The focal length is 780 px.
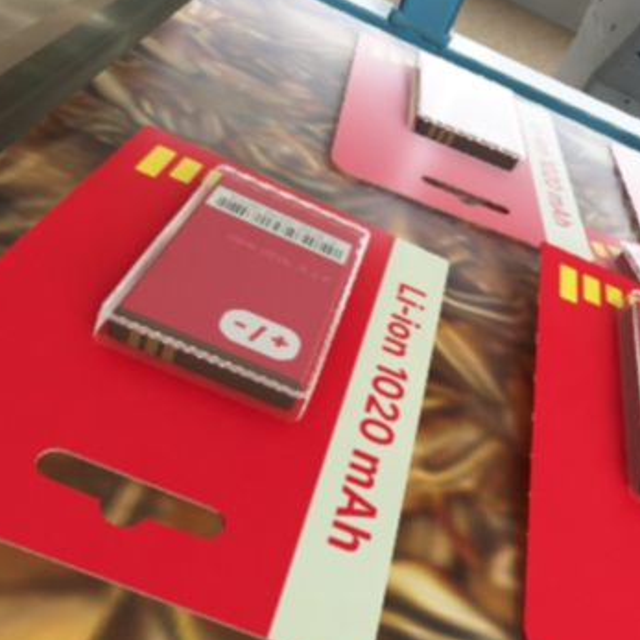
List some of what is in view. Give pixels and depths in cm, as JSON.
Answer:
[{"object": "red battery pack", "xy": [253, 358], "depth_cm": 13.4}]

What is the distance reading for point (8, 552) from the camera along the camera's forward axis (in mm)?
105

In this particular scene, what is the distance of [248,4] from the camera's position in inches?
10.67

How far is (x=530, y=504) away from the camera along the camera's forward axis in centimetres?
13.6

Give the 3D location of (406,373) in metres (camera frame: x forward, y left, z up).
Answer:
(0.156, -0.018, -0.011)

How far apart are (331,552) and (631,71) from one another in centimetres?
66.7

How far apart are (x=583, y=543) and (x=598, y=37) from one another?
2.327ft

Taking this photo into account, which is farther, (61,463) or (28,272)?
(28,272)

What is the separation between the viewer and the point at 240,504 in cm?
12.1

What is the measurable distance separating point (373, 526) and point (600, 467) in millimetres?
51

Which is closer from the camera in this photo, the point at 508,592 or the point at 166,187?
the point at 508,592

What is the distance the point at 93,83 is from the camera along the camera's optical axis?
19.7cm

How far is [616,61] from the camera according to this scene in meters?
0.665

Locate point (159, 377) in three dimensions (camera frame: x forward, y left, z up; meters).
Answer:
(0.134, 0.026, -0.010)

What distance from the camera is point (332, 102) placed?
0.238 m

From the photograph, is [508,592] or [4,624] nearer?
[4,624]

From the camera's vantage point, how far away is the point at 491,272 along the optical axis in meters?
0.197

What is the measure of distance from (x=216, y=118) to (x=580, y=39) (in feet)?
2.314
